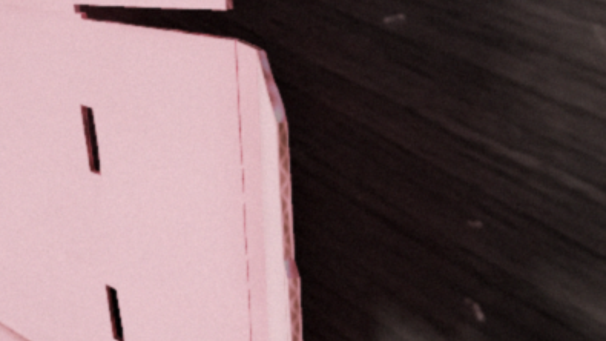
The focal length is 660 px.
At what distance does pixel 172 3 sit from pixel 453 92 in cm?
5.1

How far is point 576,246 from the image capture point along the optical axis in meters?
0.108

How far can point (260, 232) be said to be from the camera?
0.122 meters

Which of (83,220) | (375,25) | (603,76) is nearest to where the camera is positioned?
(603,76)

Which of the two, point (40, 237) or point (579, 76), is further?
point (40, 237)

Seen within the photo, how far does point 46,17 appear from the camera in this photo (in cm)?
13.7

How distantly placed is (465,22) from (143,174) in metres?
0.069

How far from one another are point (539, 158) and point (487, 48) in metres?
0.020

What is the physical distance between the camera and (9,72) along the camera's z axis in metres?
0.153

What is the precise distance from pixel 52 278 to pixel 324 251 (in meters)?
0.080

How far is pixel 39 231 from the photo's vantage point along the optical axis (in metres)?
0.169

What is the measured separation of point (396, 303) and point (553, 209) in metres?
0.034

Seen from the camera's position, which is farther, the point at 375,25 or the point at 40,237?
the point at 40,237

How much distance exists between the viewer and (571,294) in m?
0.110

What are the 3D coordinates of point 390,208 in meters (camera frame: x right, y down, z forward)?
(0.016, 0.007, 0.126)

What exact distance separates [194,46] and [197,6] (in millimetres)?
12

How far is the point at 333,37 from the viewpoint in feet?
0.422

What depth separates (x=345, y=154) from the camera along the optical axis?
0.130 meters

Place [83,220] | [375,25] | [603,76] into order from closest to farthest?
[603,76], [375,25], [83,220]

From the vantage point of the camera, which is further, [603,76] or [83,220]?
[83,220]

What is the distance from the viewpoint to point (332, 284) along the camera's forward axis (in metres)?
0.135

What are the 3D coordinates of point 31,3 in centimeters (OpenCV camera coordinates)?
(-5.9, -3.6, 13.9)

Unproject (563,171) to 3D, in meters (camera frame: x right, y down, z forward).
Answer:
(0.041, 0.000, 0.108)
